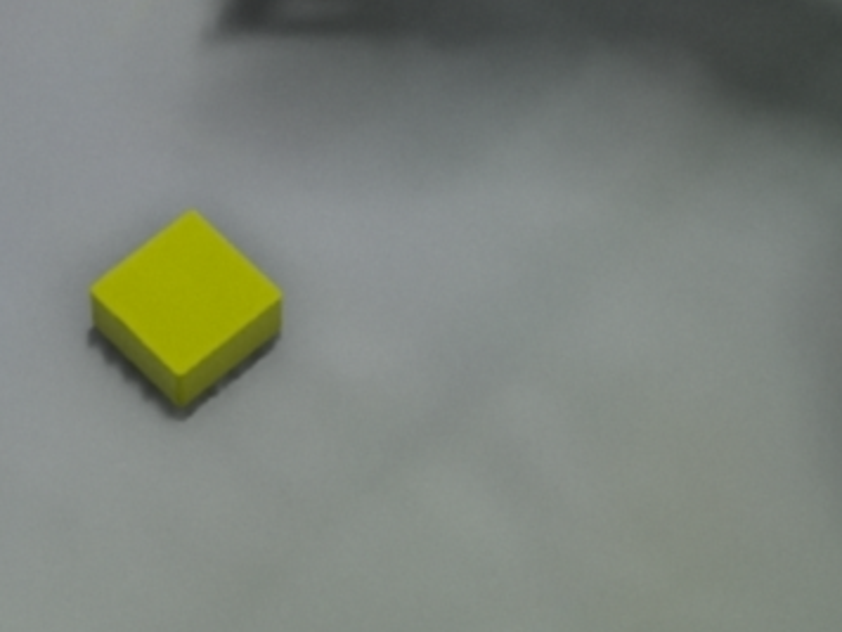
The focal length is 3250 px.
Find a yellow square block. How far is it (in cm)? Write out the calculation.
Location: (202, 294)
Opposite edges: (132, 253), (240, 361)
Size in the image = √((240 − 132)² + (361 − 253)²) = 153 px
Actual size ≈ 3.3 cm
Depth = focal length × actual size / size in the image = 3250 × 3.3 / 153 = 70.1 cm
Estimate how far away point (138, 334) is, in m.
0.694
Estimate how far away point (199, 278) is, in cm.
70.1
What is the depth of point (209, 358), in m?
0.692
